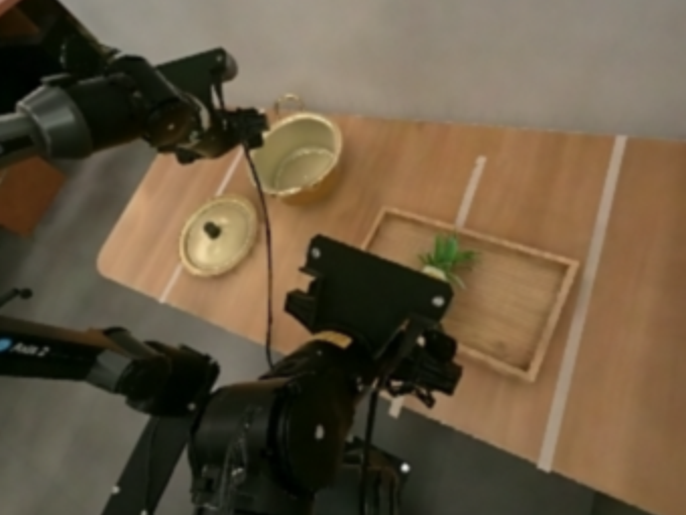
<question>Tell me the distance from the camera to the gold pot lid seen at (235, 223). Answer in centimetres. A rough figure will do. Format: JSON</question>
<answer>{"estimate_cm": 65}</answer>
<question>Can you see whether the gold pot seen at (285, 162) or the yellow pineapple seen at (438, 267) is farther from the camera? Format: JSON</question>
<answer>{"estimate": "gold pot"}</answer>
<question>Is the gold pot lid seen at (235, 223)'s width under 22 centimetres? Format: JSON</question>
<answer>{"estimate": true}</answer>
